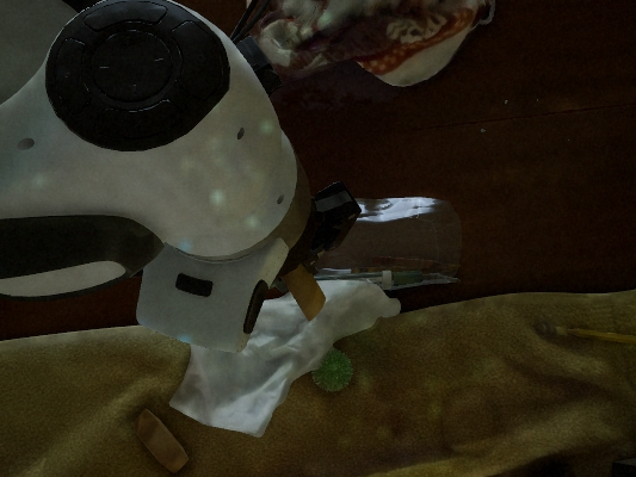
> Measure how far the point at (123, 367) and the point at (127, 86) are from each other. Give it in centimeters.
49.3 cm
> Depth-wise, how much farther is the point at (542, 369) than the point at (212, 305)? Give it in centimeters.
32.1 cm
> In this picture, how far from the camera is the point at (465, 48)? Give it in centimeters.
82.5 cm
